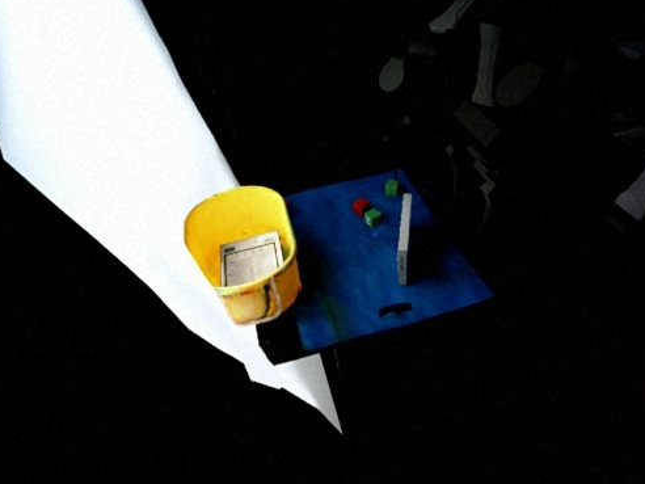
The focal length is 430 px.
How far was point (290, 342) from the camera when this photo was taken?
0.80 m

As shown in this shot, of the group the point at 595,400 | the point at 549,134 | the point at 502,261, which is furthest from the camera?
the point at 502,261

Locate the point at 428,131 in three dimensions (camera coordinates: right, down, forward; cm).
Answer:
(20.4, -21.3, 82.3)

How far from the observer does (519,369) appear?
118.1 centimetres

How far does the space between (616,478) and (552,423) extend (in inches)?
8.41

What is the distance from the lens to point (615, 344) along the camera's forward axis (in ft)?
3.00

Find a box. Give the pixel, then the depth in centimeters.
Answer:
(405, 230), 83.7 centimeters

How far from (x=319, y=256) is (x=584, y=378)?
0.69m

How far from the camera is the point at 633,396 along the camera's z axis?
98.6 cm

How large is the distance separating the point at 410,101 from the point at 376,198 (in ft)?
1.12

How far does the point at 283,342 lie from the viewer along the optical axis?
2.625ft

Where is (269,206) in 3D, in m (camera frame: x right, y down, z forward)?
(-0.118, -0.079, 0.953)

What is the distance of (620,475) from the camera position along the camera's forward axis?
110.5cm

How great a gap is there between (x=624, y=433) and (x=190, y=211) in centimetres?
116.9

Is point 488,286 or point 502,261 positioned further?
point 502,261

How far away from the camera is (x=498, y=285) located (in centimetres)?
83.8

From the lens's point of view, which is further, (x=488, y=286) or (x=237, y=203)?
(x=237, y=203)

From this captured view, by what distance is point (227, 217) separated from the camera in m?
0.97
